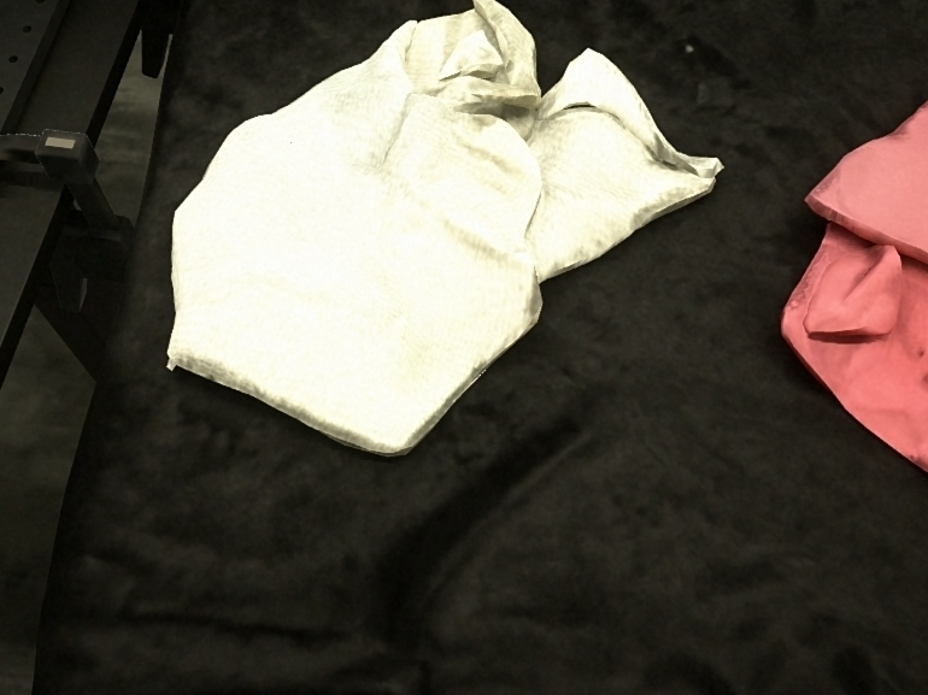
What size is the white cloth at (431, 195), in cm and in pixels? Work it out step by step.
Physical span ≈ 22.3 cm
Edge pixels: (216, 381), (596, 53)
Apparent span = √((596 − 216)² + (381 − 53)²) = 502 px
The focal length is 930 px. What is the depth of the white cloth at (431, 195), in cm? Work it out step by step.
Distance from the camera = focal length × physical span ÷ apparent span = 930 × 22.3 ÷ 502 = 41.3 cm
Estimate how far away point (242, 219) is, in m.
0.413
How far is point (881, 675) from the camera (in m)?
0.337
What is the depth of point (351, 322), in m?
0.371
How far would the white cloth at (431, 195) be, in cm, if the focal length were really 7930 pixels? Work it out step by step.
Distance from the camera = focal length × physical span ÷ apparent span = 7930 × 22.3 ÷ 502 = 352.3 cm
